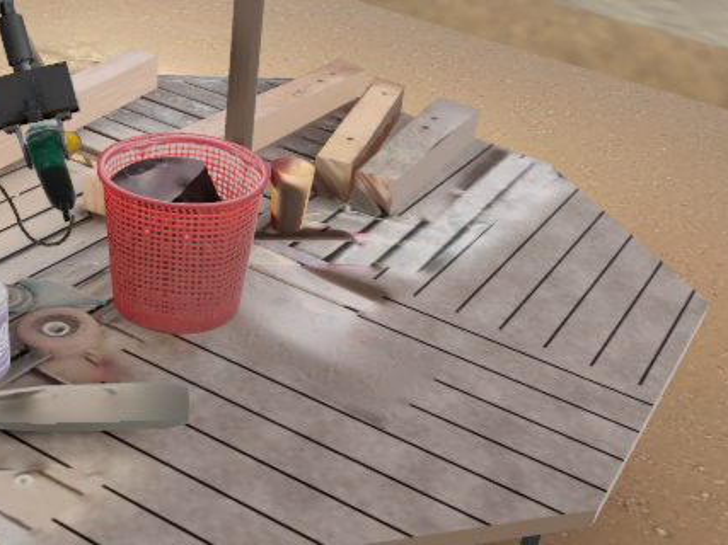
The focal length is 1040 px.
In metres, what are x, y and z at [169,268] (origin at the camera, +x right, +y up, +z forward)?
(-0.279, 0.006, 1.481)

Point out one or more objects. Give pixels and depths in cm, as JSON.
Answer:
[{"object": "red plastic mesh basket", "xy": [173, 281], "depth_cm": 149.5}, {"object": "grey wooden beam", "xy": [391, 174], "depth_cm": 197.3}, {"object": "grey elongated block", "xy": [12, 414], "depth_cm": 128.6}, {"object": "brown flap disc", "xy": [79, 322], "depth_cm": 152.6}, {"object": "green angle grinder", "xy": [48, 147], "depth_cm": 184.8}]

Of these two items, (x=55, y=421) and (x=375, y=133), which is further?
(x=375, y=133)

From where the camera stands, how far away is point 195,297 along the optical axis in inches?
59.81

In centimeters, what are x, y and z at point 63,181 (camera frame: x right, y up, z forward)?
(-51.8, 15.8, 177.7)

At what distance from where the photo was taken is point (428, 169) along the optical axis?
6.982ft

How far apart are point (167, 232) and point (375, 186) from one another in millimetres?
611

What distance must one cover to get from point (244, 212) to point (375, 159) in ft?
1.931

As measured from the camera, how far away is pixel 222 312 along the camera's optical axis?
1.571 meters

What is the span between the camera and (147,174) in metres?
1.543

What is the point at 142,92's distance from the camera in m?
2.340

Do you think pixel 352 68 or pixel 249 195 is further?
pixel 352 68

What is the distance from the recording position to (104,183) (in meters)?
1.451

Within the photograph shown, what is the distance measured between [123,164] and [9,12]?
0.486 meters

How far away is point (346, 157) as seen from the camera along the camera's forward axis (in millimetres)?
2011

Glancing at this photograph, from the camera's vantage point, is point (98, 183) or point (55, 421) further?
point (98, 183)

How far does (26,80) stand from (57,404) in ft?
2.557

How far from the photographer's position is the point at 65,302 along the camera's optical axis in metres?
1.571
